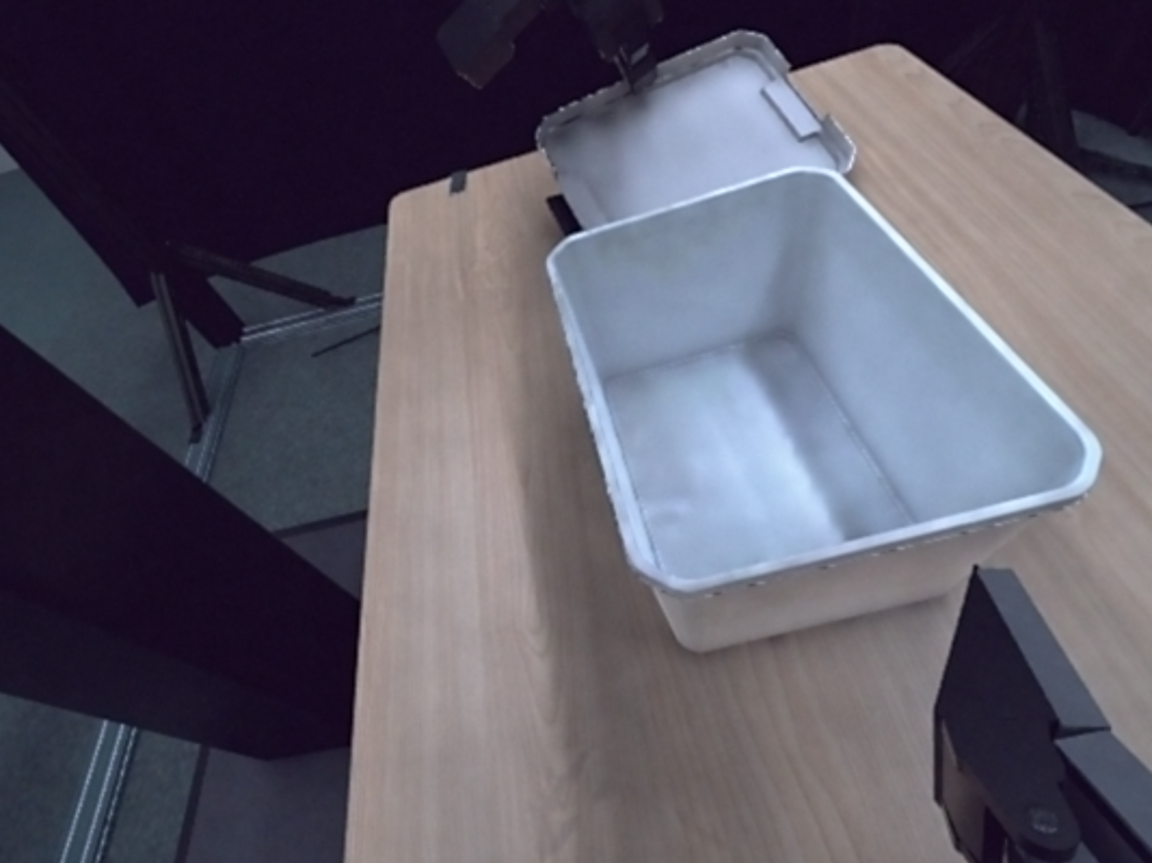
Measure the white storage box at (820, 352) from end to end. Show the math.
Real size ≈ 25.3 cm
Opposite edges: (769, 173), (893, 607)
Apparent size = √((893 - 769)² + (607 - 173)²) = 451 px
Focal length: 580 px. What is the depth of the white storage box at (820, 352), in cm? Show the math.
Depth = focal length · real size / apparent size = 580 · 25.3 / 451 = 32.5 cm
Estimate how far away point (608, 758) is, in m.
0.303
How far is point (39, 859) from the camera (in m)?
0.967
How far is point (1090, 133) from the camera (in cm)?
138.3
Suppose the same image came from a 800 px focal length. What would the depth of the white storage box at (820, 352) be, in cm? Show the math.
Depth = focal length · real size / apparent size = 800 · 25.3 / 451 = 44.9 cm
